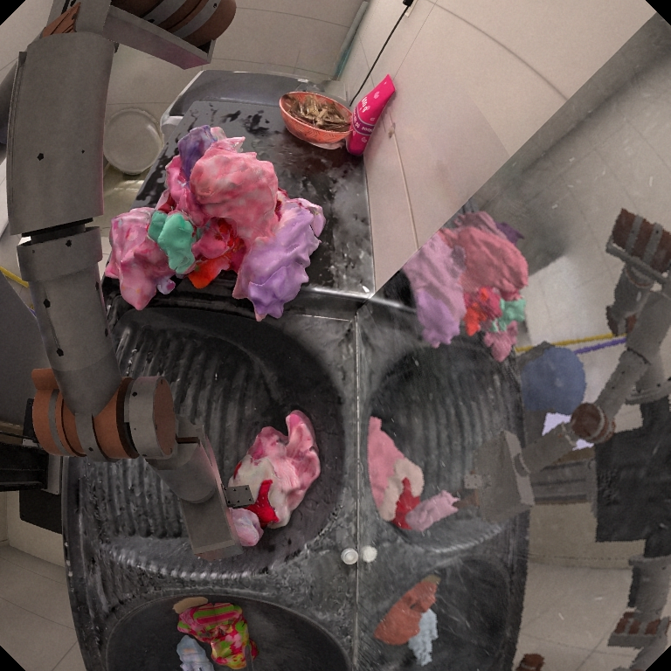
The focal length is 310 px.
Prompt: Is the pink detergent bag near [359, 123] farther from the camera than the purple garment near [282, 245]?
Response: Yes.

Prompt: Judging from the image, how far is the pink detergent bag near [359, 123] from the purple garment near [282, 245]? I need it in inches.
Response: 17.0 inches.

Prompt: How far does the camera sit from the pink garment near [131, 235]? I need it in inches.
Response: 16.9 inches.

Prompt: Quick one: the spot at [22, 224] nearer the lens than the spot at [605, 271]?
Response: Yes.

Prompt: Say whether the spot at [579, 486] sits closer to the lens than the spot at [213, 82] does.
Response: Yes.

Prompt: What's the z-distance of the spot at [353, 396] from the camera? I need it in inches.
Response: 20.5 inches.

